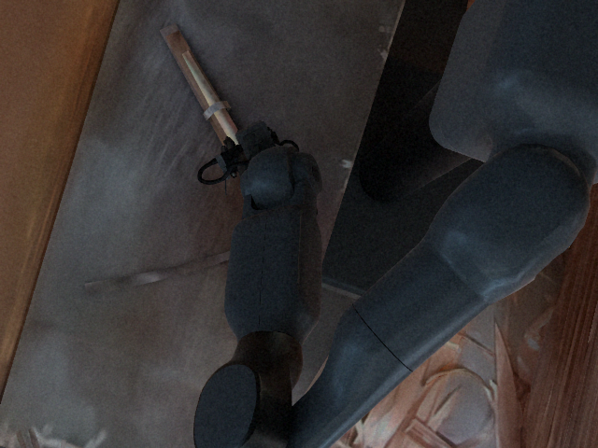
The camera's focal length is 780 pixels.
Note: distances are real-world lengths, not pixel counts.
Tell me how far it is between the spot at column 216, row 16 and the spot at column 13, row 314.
approx. 1.9 feet
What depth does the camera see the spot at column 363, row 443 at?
approx. 6.6 feet
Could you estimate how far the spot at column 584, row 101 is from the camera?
approx. 2.3 feet
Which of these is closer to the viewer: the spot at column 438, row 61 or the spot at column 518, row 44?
the spot at column 518, row 44
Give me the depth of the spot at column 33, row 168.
approx. 4.1 feet
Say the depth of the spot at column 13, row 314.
approx. 4.1 feet
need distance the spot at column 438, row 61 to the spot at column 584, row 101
approx. 4.9 feet
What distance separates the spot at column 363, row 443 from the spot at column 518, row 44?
approx. 4.9 feet
